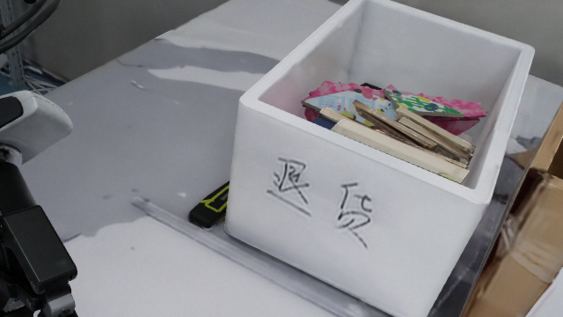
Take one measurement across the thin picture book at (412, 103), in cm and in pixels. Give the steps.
Real size ≈ 10.3 cm
Edge pixels: (384, 95), (459, 117)
Apparent size = √((459 − 384)² + (117 − 95)²) = 78 px
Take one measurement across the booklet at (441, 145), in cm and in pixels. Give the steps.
Real size ≈ 9.3 cm
Edge pixels: (398, 121), (470, 161)
Apparent size = √((470 − 398)² + (161 − 121)²) = 82 px
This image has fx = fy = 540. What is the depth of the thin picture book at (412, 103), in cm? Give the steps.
Depth = focal length × real size / apparent size = 540 × 10.3 / 78 = 71.3 cm
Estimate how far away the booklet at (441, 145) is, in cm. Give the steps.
Depth = focal length × real size / apparent size = 540 × 9.3 / 82 = 61.2 cm
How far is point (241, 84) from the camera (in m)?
0.995
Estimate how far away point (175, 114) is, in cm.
89.3
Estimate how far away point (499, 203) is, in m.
0.833
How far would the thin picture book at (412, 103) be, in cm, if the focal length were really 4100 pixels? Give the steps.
Depth = focal length × real size / apparent size = 4100 × 10.3 / 78 = 541.4 cm
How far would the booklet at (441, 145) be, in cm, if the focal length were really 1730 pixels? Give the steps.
Depth = focal length × real size / apparent size = 1730 × 9.3 / 82 = 196.2 cm
